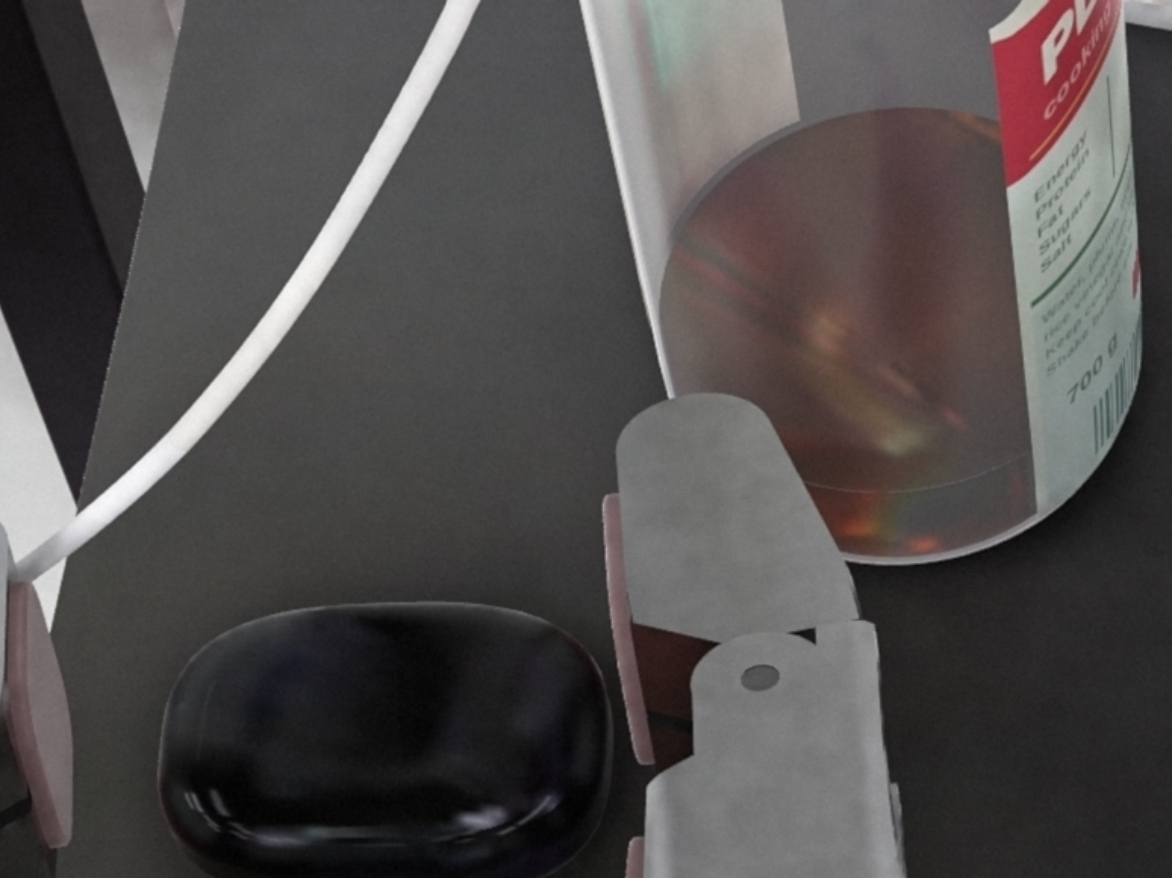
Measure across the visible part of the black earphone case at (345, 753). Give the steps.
Physical size ≈ 6.4 cm
Endpoints: (159, 753), (613, 753)
Apparent size = 613 − 159 = 454 px
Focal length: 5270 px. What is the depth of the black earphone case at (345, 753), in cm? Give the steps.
Depth = focal length × physical size / apparent size = 5270 × 6.4 / 454 = 74.3 cm
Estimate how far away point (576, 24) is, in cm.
81.9
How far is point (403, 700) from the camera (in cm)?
73.0
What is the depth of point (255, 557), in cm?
77.8
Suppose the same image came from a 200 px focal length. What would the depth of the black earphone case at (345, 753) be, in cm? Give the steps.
Depth = focal length × physical size / apparent size = 200 × 6.4 / 454 = 2.8 cm
